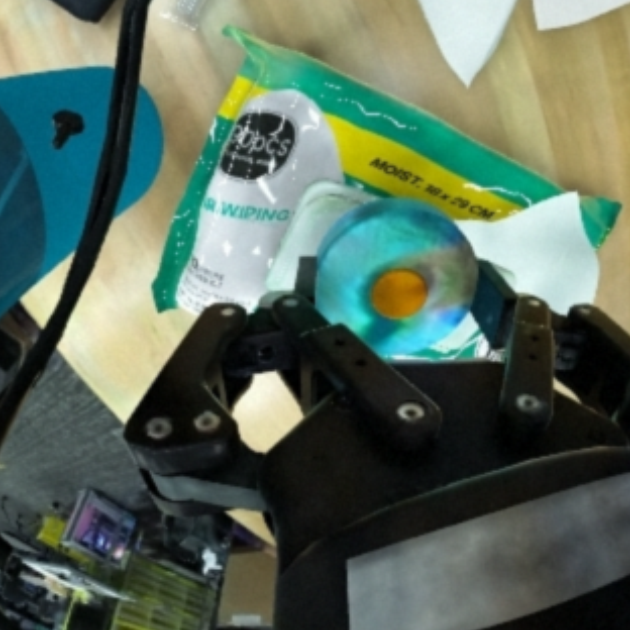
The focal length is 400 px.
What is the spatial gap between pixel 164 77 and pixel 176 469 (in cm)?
20.2

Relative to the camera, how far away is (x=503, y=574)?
29 mm

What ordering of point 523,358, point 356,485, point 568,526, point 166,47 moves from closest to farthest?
point 568,526 → point 356,485 → point 523,358 → point 166,47

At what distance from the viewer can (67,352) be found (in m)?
0.316

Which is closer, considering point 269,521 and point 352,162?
point 269,521

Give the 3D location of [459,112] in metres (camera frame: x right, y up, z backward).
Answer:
(0.078, 0.108, -0.183)

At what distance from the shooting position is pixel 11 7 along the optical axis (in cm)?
14.8

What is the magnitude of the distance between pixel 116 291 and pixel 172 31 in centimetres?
18.4

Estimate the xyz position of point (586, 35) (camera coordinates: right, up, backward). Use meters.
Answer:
(0.154, 0.152, -0.144)

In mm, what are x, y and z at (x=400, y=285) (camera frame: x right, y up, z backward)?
(33, 11, -148)

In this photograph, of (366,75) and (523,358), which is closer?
(523,358)

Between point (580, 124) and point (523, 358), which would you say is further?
point (580, 124)

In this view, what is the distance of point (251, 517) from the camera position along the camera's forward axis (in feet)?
1.518

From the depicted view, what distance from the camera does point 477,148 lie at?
0.512 feet

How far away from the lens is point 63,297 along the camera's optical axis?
0.309ft

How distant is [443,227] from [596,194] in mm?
153

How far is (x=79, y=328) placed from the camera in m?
0.296

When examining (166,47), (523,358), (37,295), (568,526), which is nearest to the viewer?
(568,526)

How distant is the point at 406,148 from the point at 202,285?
117 mm

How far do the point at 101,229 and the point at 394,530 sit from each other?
0.353ft

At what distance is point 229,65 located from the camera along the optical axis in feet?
0.580

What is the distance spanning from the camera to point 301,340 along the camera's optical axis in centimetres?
10.0

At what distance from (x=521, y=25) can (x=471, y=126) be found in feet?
0.220
